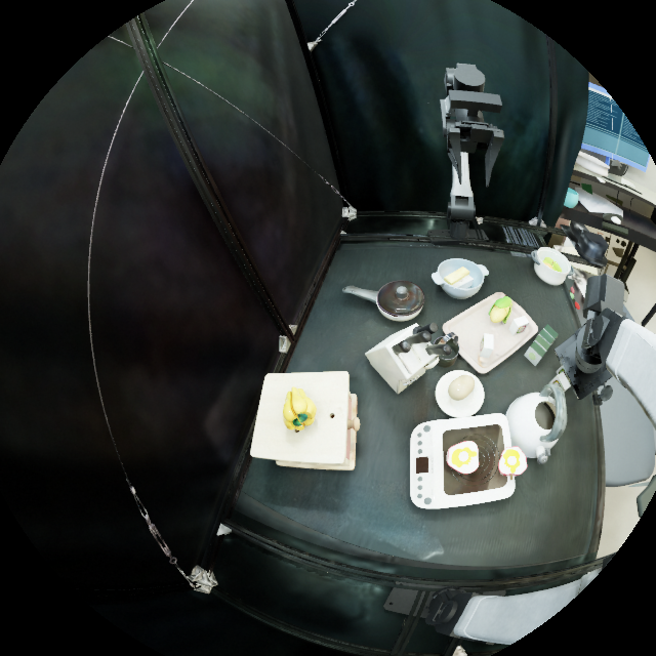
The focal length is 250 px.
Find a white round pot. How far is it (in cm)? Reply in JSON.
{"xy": [545, 273], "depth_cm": 50.3}
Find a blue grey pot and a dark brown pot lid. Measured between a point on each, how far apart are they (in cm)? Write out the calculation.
Blue grey pot: pixel (461, 294), depth: about 53.3 cm
Dark brown pot lid: pixel (396, 304), depth: about 54.9 cm
Offset across the image: about 16.4 cm
Depth offset = 54.9 - 53.3 = 1.6 cm
Straight-line distance = sqrt(offset across the image^2 + depth offset^2) = sqrt(16.4^2 + 1.6^2) = 16.5 cm
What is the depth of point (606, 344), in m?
0.143
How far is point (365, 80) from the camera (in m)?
0.488
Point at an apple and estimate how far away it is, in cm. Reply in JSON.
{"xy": [456, 457], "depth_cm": 31.5}
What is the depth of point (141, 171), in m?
0.206
